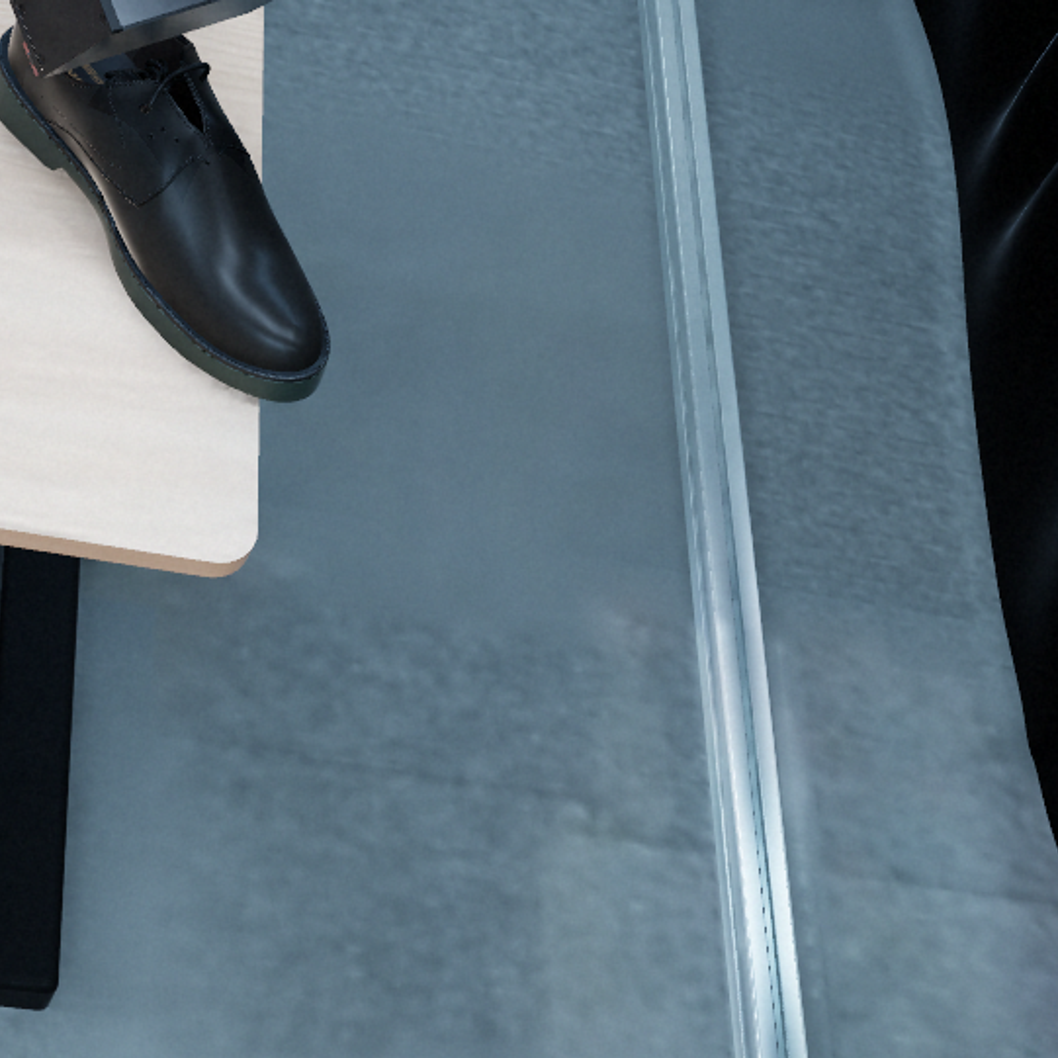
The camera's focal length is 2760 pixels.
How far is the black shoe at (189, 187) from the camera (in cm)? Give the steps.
Real size ≈ 10.0 cm
Endpoints: (108, 248), (244, 148)
Apparent size = √((244 - 108)² + (248 - 148)²) = 169 px
Distance = focal length × real size / apparent size = 2760 × 10.0 / 169 = 163.3 cm
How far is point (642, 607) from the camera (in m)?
2.539
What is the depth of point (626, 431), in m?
2.644
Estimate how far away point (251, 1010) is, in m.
2.200
